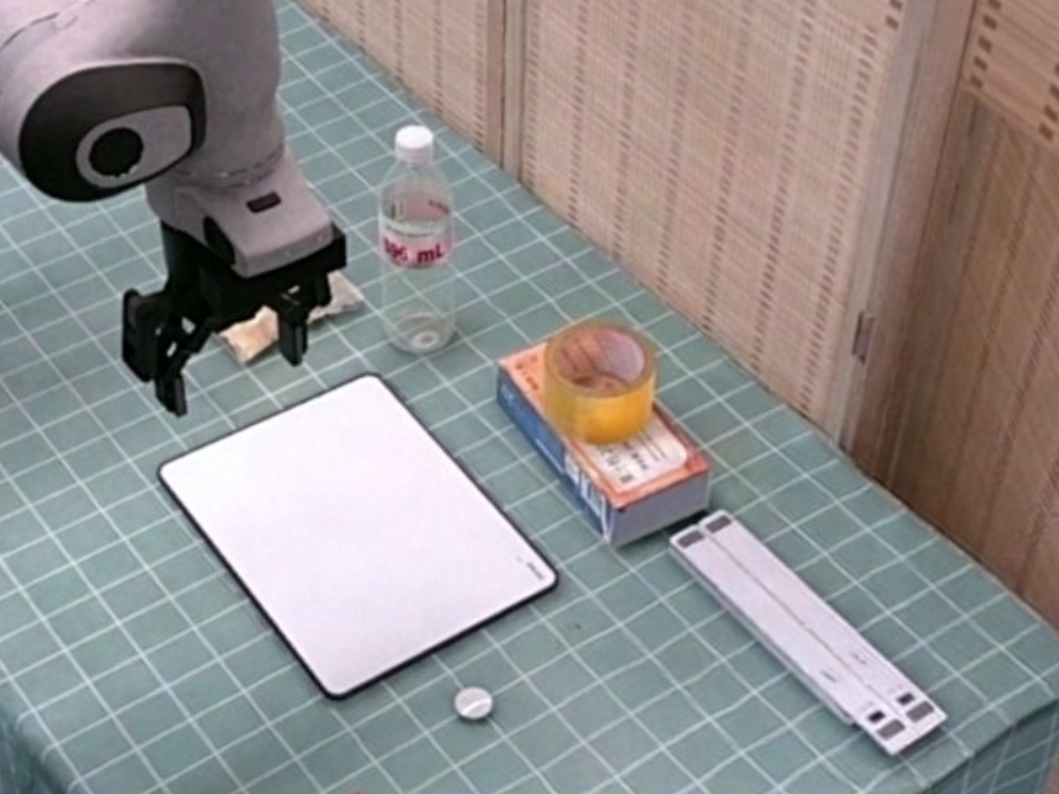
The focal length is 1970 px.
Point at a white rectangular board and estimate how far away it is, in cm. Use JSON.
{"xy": [276, 499], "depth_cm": 167.1}
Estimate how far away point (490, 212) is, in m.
1.930
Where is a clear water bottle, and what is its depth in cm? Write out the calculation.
Position in the image: (415, 269)
Edge pixels: (381, 256), (453, 255)
Span in pixels = sqrt((453 - 381)^2 + (256 - 255)^2) = 72 px
Physical span ≈ 6.4 cm
Distance = focal length * physical span / span in pixels = 1970 * 6.4 / 72 = 175.1 cm
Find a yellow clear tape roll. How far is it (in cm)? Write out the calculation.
Position in the image: (600, 413)
Edge pixels: (596, 444), (601, 320)
Span in pixels = sqrt((601 - 596)^2 + (444 - 320)^2) = 124 px
Physical span ≈ 11.0 cm
Distance = focal length * physical span / span in pixels = 1970 * 11.0 / 124 = 174.8 cm
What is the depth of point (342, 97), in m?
2.036
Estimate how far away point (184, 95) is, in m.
1.099
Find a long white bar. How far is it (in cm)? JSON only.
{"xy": [760, 606], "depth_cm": 160.4}
